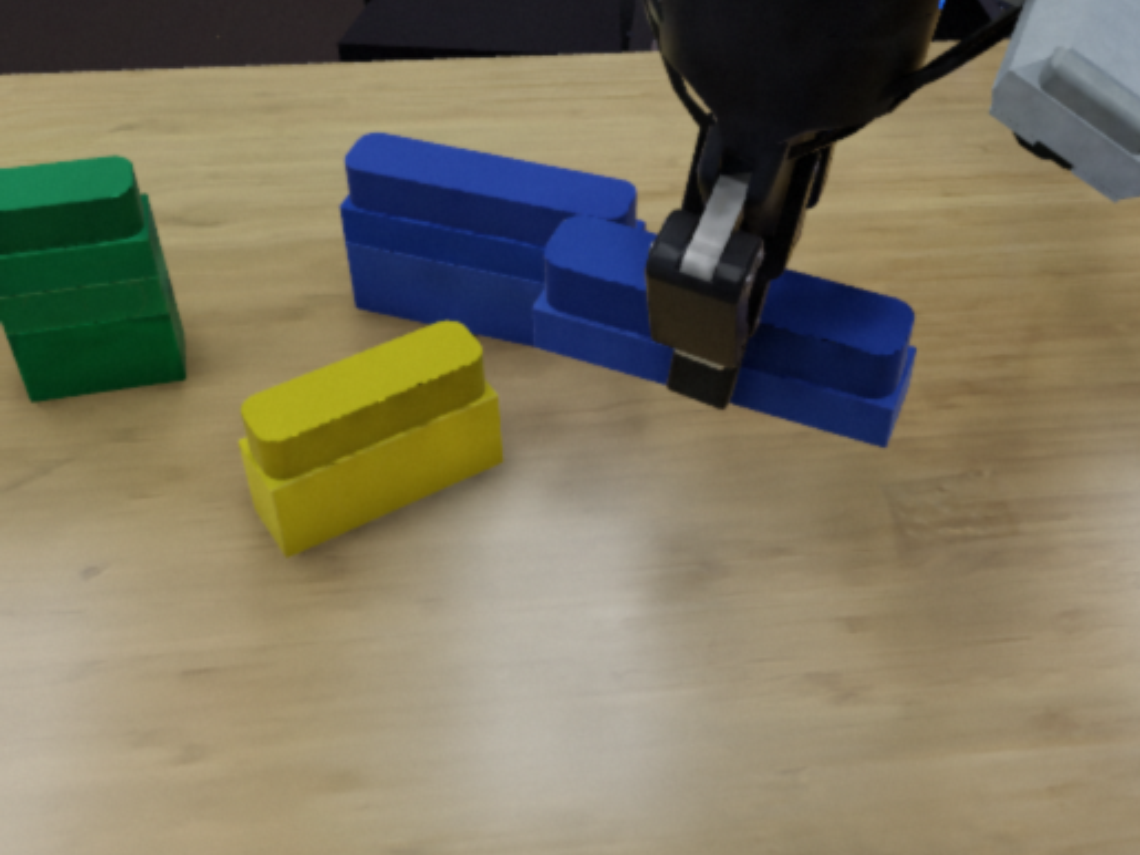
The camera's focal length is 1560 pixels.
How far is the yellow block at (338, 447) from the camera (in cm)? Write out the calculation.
True span ≈ 9.8 cm
Edges: (248, 484), (491, 387)
Apparent span = √((491 − 248)² + (484 − 387)²) = 262 px
Distance = focal length × true span / apparent span = 1560 × 9.8 / 262 = 58.4 cm
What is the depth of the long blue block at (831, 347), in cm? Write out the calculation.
True span ≈ 4.9 cm
Edges: (809, 427), (849, 286)
Apparent span = √((849 − 809)² + (427 − 286)²) = 147 px
Distance = focal length × true span / apparent span = 1560 × 4.9 / 147 = 52.0 cm
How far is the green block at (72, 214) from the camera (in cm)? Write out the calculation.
True span ≈ 4.8 cm
Edges: (66, 162), (81, 285)
Apparent span = √((81 − 66)² + (285 − 162)²) = 124 px
Distance = focal length × true span / apparent span = 1560 × 4.8 / 124 = 60.4 cm
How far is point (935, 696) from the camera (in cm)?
56.1
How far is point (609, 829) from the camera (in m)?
0.518
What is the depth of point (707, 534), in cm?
61.2
